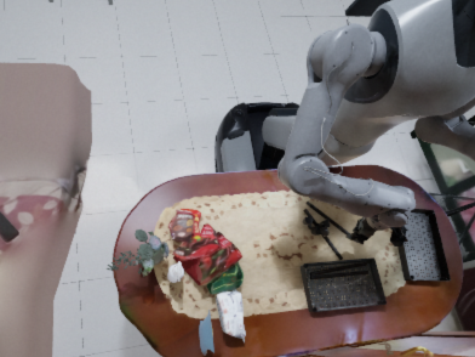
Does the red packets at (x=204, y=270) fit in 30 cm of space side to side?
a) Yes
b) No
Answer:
a) Yes
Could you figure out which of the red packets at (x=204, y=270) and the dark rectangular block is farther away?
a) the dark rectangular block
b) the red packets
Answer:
a) the dark rectangular block
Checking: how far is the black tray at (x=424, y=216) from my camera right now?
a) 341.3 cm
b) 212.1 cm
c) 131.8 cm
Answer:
c) 131.8 cm
